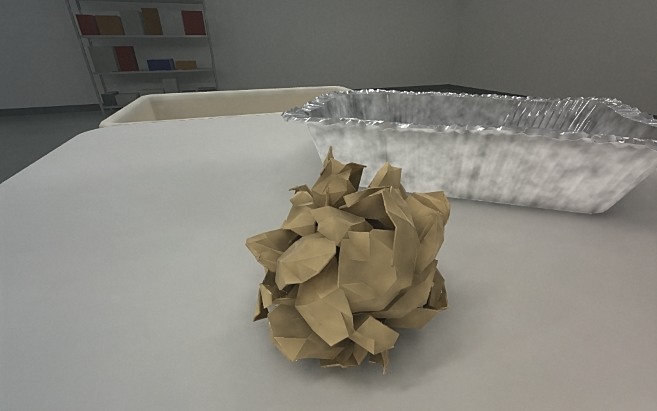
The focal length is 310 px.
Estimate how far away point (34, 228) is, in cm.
17.1
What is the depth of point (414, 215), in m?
0.099
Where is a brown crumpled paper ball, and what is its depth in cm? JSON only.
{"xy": [357, 270], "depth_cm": 7.6}
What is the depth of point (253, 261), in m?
0.144
